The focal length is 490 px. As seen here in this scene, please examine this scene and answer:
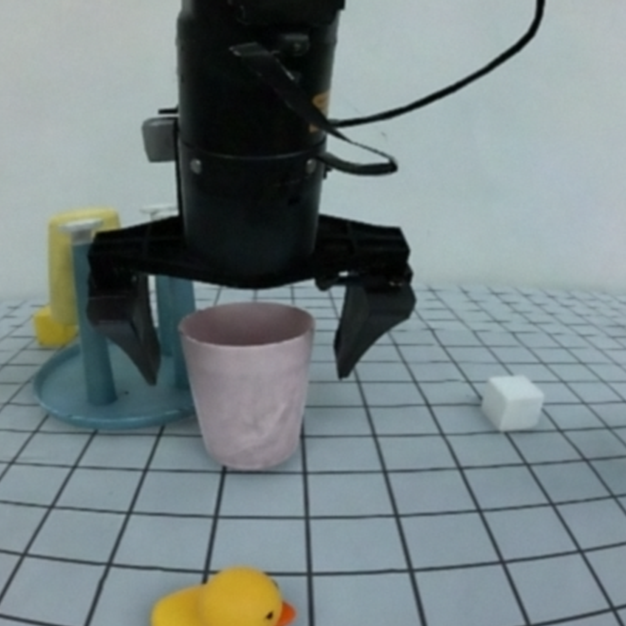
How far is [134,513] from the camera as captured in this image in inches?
8.95

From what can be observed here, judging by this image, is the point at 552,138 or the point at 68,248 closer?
the point at 68,248

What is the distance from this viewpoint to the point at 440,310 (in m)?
0.57

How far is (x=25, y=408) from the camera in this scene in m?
0.33

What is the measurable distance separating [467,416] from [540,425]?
5.7 centimetres

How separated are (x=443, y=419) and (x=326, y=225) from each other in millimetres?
175

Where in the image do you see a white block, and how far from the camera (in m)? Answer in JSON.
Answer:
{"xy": [513, 403], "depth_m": 0.308}

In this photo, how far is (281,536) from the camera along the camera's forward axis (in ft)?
0.72

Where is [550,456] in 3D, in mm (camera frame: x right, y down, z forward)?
(159, 88, 286)

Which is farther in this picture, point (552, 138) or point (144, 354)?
point (552, 138)

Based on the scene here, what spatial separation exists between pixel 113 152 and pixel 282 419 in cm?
48.3

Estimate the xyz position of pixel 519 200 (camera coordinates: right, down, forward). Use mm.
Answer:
(303, -170, 664)

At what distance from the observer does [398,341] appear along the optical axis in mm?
469

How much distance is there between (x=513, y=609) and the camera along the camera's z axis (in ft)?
0.57

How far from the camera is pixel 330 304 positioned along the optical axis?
0.58 m

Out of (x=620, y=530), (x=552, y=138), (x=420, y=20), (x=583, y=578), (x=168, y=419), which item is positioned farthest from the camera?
(x=552, y=138)

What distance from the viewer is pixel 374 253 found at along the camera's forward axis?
8.36 inches

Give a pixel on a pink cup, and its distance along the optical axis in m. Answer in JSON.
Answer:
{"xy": [268, 357], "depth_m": 0.235}

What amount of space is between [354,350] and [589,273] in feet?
2.10
